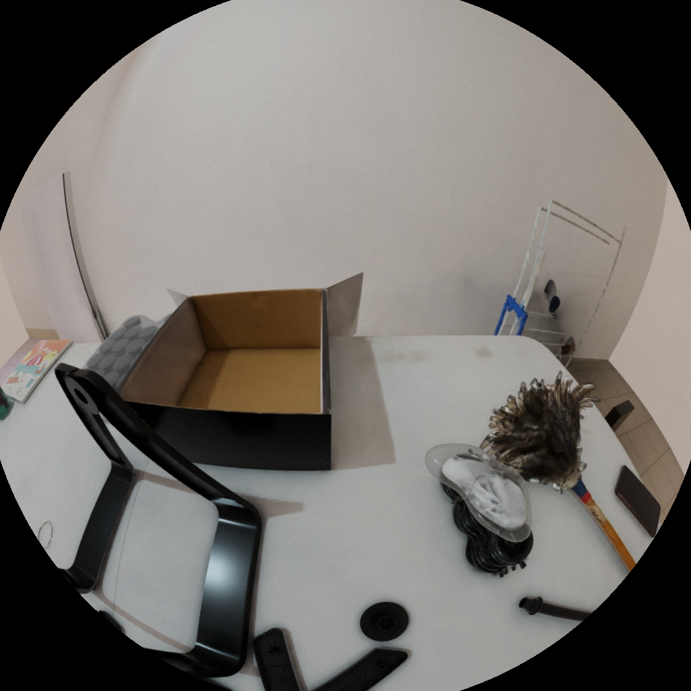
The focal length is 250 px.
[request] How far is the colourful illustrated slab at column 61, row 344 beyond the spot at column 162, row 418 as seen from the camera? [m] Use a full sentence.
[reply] The extra depth of the colourful illustrated slab at column 61, row 344 over the spot at column 162, row 418 is 0.218m.
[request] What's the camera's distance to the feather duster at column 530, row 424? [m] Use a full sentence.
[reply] In camera coordinates, the feather duster at column 530, row 424 has a depth of 0.275m.
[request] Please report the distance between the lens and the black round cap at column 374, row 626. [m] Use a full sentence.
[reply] The picture puts the black round cap at column 374, row 626 at a depth of 0.137m.
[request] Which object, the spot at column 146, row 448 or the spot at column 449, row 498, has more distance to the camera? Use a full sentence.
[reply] When the spot at column 146, row 448 and the spot at column 449, row 498 are compared by camera distance, the farther is the spot at column 449, row 498.
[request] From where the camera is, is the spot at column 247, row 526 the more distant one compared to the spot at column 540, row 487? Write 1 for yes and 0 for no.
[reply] 0
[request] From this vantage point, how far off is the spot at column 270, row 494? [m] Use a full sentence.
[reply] The spot at column 270, row 494 appears at a camera distance of 0.267m.
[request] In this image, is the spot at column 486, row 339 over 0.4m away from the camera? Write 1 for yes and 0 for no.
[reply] 1
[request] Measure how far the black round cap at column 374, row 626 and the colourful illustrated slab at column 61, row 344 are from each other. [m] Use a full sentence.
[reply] The straight-line distance between the black round cap at column 374, row 626 and the colourful illustrated slab at column 61, row 344 is 1.067m.
